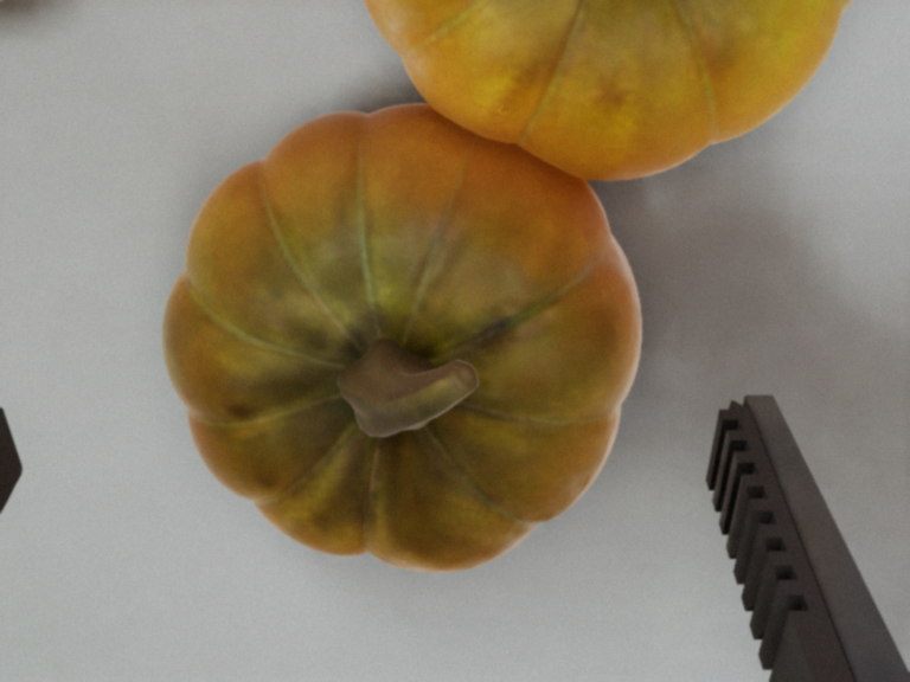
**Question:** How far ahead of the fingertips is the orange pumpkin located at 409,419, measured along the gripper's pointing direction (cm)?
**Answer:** 0.6 cm

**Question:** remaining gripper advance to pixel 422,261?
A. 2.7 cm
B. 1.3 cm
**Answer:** A

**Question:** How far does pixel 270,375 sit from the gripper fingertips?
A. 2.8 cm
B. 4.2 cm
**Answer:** A

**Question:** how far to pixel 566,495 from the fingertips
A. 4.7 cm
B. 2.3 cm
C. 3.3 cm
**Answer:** A

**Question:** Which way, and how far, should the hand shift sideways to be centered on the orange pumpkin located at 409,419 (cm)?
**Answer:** right 0.6 cm

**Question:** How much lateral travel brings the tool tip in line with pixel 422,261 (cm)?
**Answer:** right 0.7 cm

